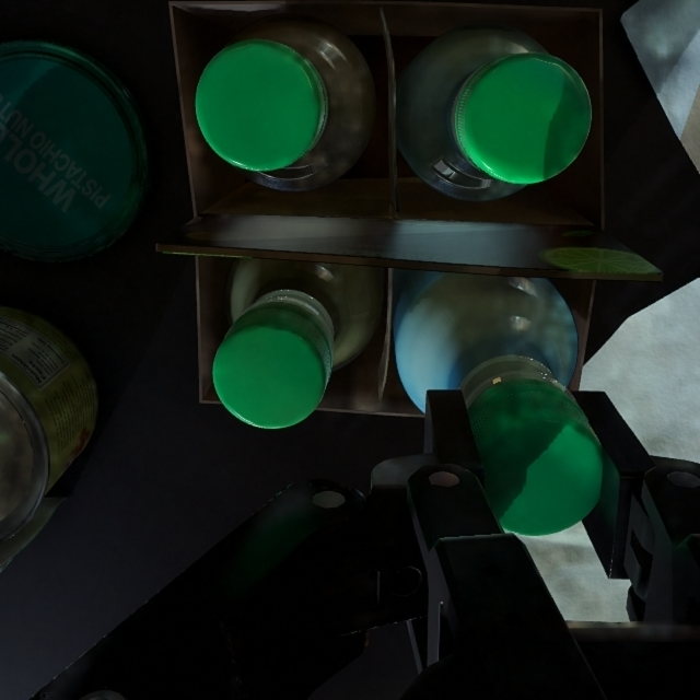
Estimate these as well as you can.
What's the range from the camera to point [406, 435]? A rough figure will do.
36 cm
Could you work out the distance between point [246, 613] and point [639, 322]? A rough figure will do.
28 cm
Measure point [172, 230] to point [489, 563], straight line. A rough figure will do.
26 cm
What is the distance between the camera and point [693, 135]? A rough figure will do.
31 cm
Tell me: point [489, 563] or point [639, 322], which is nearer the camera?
Point [489, 563]
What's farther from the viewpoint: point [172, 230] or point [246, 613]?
Point [172, 230]
